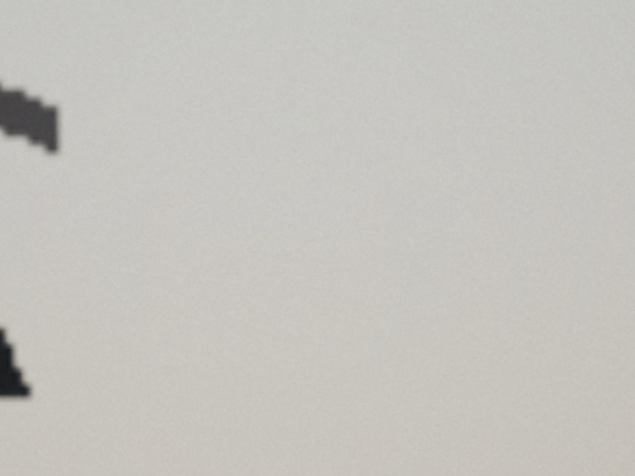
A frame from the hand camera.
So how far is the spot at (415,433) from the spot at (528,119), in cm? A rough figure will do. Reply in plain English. The 3D distance between the spot at (415,433) and the spot at (528,119) comes to 2 centimetres.
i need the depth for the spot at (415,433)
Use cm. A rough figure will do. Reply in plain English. From the viewpoint of this photo, the spot at (415,433) is 8 centimetres away.
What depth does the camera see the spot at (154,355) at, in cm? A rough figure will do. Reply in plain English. The camera's distance to the spot at (154,355) comes out to 8 centimetres.
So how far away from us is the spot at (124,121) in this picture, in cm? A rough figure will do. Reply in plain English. Relative to the camera, the spot at (124,121) sits at a depth of 8 centimetres.
